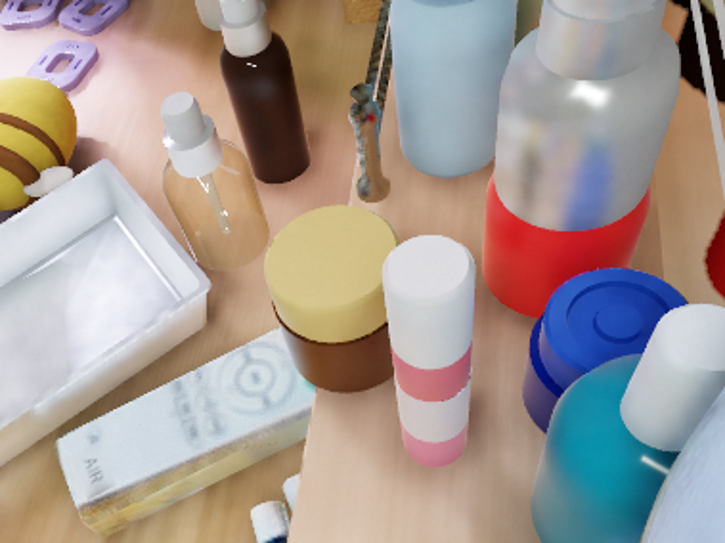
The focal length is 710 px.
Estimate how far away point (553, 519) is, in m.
0.147
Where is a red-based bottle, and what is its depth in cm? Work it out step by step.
Pixel: (592, 92)
Endpoints: (497, 132), (659, 154)
Size in pixels = sqrt((659 - 497)**2 + (154 - 132)**2) = 163 px
True size ~ 3.3 cm
Depth = focal length * true size / size in pixels = 710 * 3.3 / 163 = 14.4 cm
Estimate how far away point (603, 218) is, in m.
0.160
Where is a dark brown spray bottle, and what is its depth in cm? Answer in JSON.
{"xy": [247, 85], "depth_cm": 32.9}
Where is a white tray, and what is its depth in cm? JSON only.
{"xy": [94, 282], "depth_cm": 37.6}
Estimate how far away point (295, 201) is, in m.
0.376
